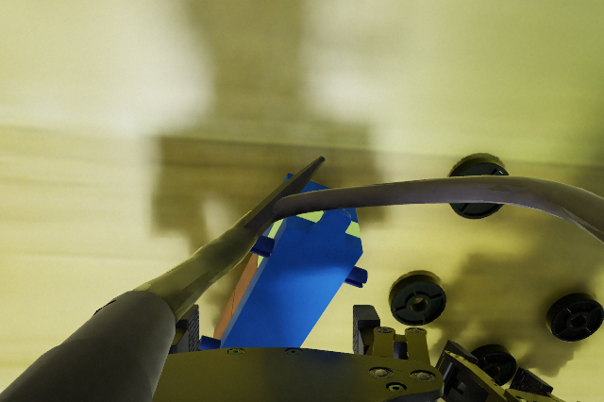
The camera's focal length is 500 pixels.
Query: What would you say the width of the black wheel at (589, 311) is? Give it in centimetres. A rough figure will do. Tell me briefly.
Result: Just about 3 cm.
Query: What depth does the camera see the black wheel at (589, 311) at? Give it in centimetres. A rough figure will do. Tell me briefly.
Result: I'd estimate 25 cm.
